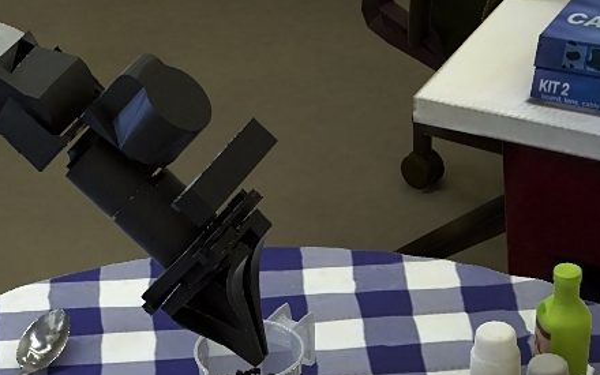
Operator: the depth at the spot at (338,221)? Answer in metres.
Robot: 3.57
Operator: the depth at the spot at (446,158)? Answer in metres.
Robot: 3.72
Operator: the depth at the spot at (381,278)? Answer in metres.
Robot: 2.06
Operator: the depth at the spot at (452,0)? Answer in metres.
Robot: 3.24
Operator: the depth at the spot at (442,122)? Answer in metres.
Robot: 2.34
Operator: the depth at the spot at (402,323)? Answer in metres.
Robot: 2.00
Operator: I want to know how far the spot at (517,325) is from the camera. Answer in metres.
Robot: 2.00
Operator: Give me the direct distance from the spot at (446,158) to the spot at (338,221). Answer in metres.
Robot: 0.24
